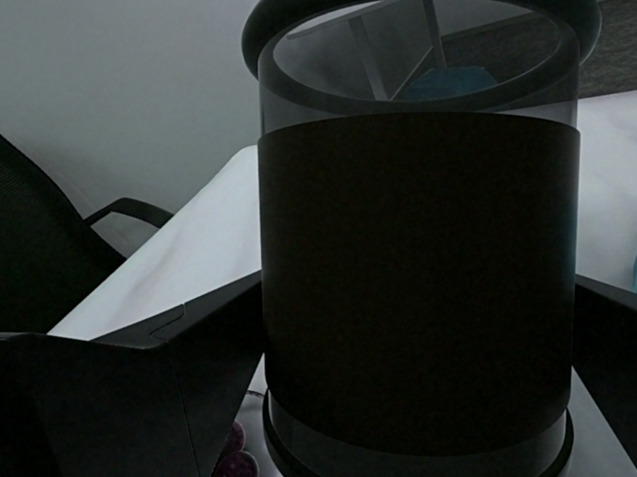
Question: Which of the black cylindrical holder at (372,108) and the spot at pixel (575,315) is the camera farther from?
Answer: spot at pixel (575,315)

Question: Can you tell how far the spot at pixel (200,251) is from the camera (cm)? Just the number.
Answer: 34.0

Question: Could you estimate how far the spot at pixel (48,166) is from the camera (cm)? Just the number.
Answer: 93.4

